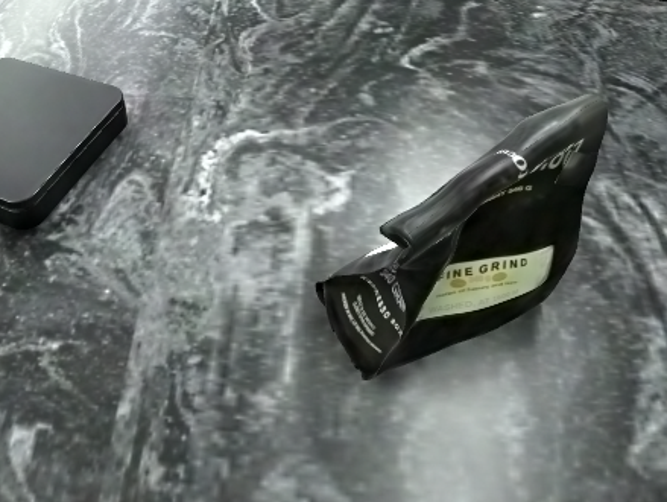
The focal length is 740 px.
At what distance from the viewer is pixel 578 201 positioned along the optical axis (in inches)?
14.81

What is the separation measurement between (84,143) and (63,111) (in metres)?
0.037

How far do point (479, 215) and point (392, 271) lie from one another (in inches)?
2.03

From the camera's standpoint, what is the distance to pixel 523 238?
37.6 centimetres

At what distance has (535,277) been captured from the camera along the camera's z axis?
399 millimetres

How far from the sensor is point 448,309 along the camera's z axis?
0.391 metres

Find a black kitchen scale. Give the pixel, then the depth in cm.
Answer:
(9, 134), 47.0 cm

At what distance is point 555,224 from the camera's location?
1.243 feet

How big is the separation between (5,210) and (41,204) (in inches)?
0.95

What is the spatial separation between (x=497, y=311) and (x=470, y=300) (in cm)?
2.8

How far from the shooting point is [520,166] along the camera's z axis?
1.049ft

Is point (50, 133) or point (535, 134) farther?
point (50, 133)

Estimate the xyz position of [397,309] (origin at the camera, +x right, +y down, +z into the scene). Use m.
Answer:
(0.032, 0.029, 0.373)

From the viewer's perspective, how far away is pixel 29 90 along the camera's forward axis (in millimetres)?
502

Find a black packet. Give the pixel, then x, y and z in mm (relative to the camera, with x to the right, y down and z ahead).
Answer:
(468, 256), at (69, 3, 374)

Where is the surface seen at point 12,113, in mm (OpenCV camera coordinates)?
(-226, -97, 485)

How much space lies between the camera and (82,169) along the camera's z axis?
1.580 ft
